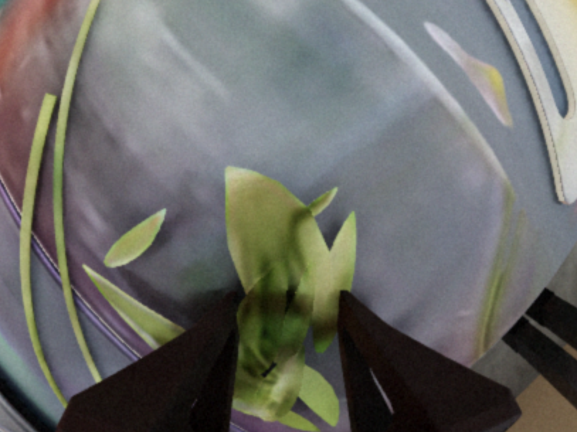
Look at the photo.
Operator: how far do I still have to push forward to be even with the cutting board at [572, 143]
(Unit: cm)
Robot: 2.6 centimetres.
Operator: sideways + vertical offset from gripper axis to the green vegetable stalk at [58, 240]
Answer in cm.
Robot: 12.3 centimetres left and 1.3 centimetres up.
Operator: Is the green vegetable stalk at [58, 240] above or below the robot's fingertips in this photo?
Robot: Above.
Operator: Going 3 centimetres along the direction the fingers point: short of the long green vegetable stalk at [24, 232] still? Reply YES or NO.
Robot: NO.
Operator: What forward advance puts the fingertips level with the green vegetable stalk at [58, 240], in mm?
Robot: 17 millimetres.
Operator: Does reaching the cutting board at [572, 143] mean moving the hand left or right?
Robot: Right.
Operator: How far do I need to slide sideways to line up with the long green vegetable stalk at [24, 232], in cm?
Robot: 15.4 centimetres left.
